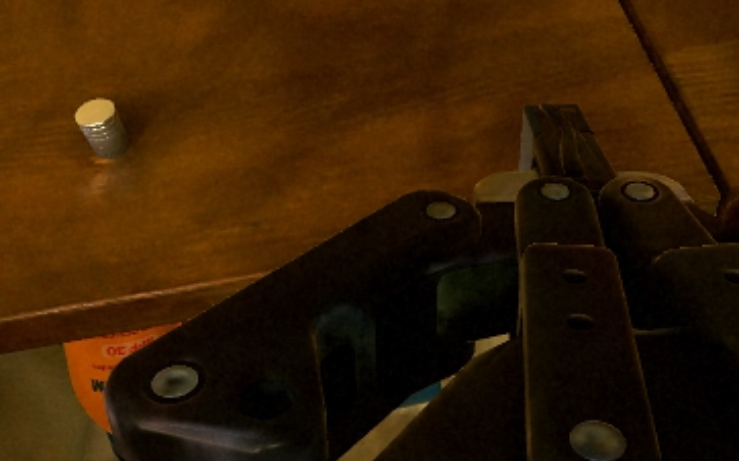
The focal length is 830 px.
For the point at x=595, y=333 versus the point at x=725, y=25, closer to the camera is the point at x=595, y=333.
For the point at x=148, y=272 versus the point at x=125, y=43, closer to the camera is the point at x=148, y=272.
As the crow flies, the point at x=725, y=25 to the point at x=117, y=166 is 203 mm.
